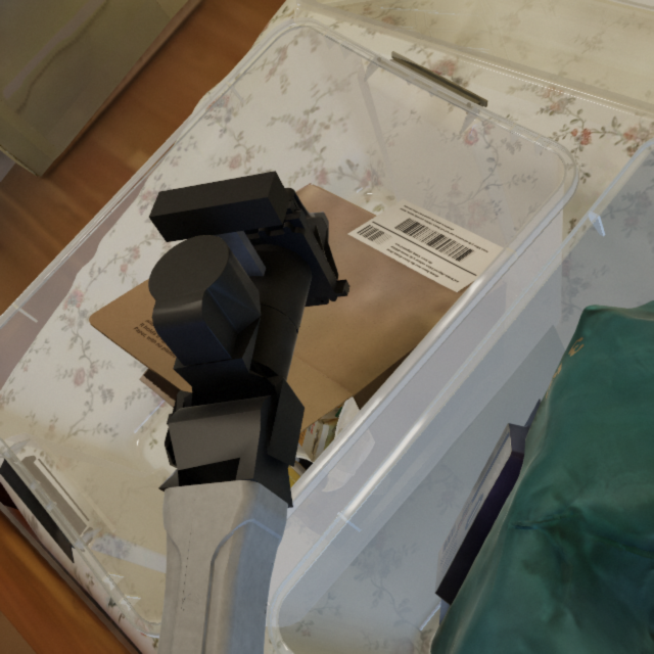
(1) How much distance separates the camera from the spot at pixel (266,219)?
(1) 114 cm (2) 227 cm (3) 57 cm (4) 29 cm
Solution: (3) 57 cm
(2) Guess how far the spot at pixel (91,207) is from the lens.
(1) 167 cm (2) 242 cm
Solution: (2) 242 cm
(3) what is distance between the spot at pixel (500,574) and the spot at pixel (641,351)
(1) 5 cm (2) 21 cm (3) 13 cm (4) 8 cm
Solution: (2) 21 cm
